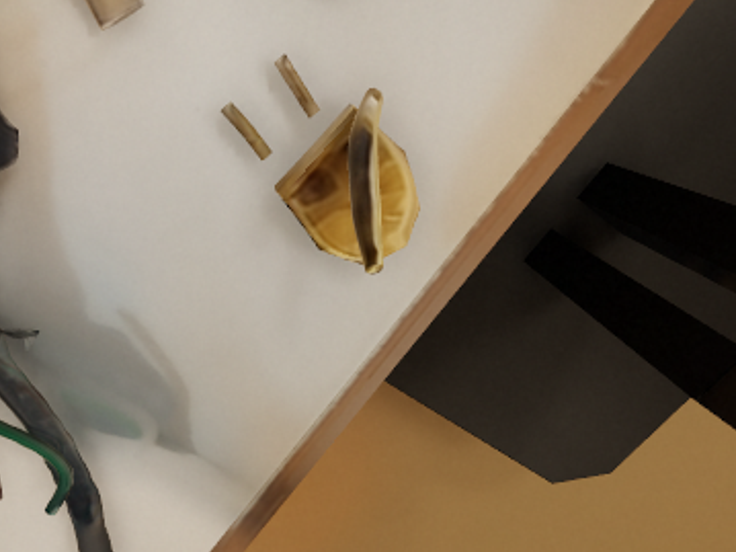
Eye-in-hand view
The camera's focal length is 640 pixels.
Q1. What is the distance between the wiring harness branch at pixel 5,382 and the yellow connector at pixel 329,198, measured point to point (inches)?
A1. 4.6 in

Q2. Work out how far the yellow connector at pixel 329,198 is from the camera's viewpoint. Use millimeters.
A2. That's 189 mm.

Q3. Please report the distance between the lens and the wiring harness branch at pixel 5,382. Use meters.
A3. Depth: 0.188 m.

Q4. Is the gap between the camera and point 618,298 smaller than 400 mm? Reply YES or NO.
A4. NO

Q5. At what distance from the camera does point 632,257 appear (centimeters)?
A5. Somewhere near 86.2 cm.

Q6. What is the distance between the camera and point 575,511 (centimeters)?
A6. Close to 131.7 cm.

